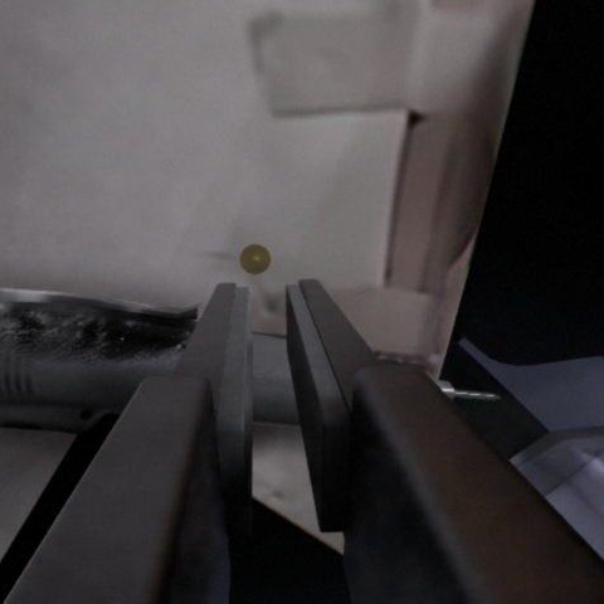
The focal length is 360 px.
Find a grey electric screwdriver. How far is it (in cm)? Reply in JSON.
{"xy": [6, 345], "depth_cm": 11.8}
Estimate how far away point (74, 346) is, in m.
0.119
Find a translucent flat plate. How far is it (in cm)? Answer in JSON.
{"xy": [542, 462], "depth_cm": 57.7}
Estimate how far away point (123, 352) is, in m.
0.121
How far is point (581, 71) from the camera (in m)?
0.425
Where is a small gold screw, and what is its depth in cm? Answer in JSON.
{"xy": [257, 263], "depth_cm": 13.5}
